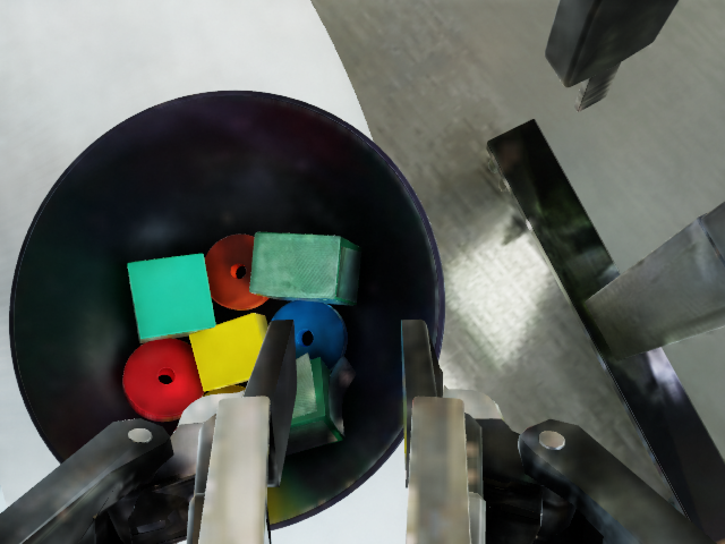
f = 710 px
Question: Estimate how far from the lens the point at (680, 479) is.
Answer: approx. 89.9 cm

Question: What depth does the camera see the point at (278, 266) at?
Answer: approx. 29.9 cm

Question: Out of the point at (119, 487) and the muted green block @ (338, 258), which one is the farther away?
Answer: the muted green block @ (338, 258)

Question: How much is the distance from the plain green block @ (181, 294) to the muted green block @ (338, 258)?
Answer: approx. 7.3 cm

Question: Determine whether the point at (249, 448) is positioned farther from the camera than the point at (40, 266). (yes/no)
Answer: no

